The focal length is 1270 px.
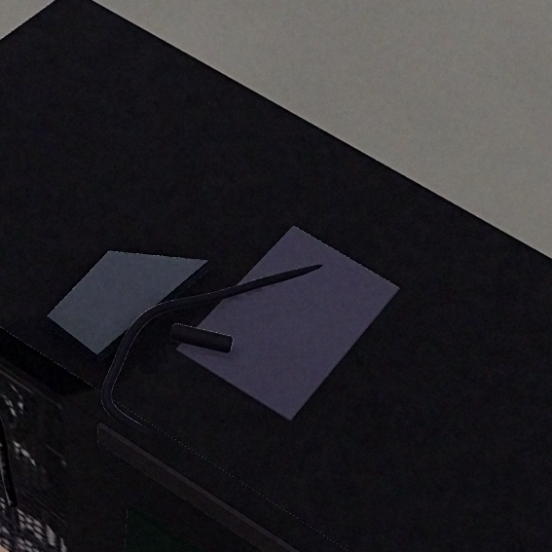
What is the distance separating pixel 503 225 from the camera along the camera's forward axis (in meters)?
1.389

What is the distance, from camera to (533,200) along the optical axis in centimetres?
142.0

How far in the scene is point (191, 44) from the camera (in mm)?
1512

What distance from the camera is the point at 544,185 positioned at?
56.61 inches

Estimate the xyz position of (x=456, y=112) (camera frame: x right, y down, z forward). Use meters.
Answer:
(0.212, -0.192, 1.497)

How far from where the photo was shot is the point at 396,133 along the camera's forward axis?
146.0cm

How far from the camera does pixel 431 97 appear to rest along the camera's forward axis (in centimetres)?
150.8

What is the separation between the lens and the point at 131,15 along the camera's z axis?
153.1 cm

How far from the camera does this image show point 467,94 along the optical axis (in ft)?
4.986

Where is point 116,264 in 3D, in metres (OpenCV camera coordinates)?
(-0.071, -0.005, 0.573)

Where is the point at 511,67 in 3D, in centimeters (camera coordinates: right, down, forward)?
(28.9, -25.5, 156.3)

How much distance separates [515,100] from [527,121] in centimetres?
3.5

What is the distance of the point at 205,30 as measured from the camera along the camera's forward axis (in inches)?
60.26
